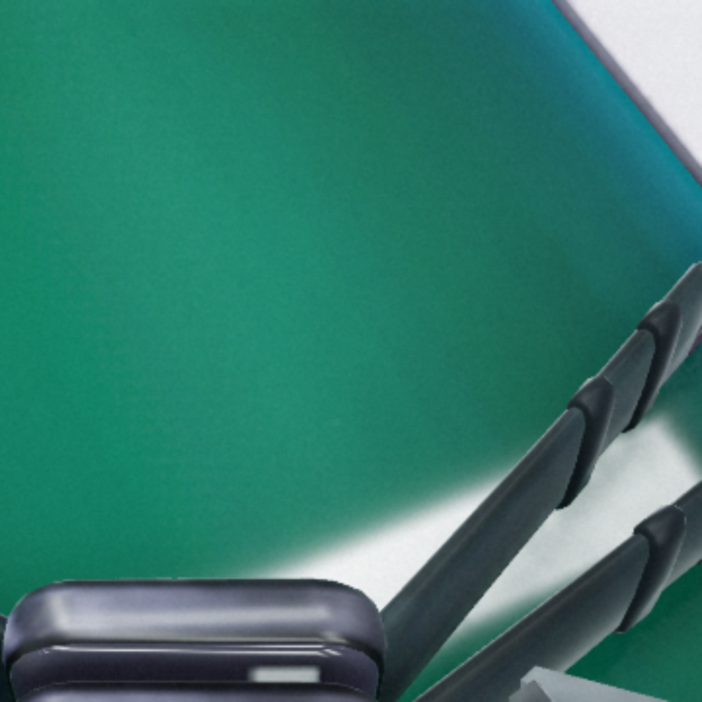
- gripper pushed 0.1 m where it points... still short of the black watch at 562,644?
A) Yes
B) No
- B)
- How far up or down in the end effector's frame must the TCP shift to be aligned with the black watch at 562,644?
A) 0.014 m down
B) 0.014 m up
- A)
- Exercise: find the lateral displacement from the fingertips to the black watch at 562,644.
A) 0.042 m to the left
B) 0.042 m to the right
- B)
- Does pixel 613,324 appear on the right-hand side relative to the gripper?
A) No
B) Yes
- B)
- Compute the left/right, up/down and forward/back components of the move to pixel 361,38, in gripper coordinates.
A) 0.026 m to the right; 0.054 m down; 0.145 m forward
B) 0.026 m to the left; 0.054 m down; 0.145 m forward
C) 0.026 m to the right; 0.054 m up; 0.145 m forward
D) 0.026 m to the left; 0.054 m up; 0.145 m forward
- C)
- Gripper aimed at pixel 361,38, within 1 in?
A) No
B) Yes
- A)
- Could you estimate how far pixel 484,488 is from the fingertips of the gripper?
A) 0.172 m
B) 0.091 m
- B)
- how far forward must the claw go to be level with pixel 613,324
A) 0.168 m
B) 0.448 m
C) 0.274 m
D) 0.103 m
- D)
